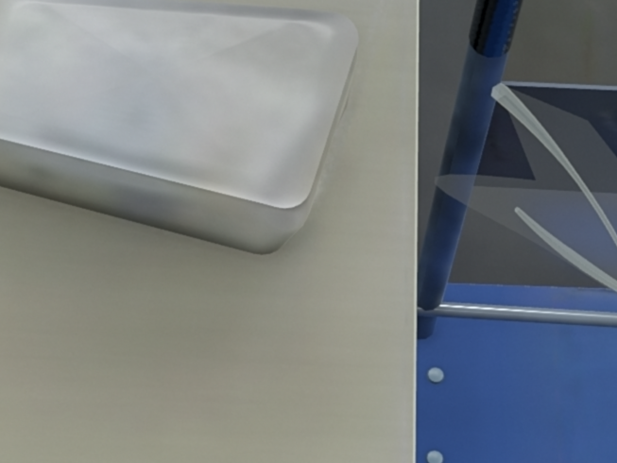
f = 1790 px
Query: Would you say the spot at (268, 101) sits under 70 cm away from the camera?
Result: No
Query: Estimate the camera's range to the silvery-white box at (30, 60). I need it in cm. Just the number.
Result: 93.2
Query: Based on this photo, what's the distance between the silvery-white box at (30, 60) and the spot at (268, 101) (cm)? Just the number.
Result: 12.5
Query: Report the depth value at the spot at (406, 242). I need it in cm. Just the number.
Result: 96.4
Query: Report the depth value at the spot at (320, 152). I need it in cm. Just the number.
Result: 92.7
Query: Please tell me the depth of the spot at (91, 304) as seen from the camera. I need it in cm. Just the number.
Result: 93.1
